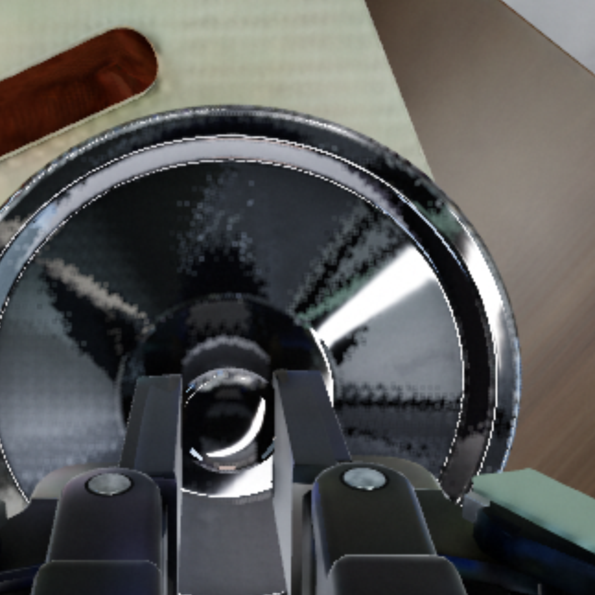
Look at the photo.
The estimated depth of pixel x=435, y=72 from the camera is 0.318 metres.
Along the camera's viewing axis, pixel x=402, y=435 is 0.171 metres out.
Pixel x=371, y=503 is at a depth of 0.112 metres.
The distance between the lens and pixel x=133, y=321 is 0.158 metres.
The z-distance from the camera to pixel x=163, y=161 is 0.153 metres.
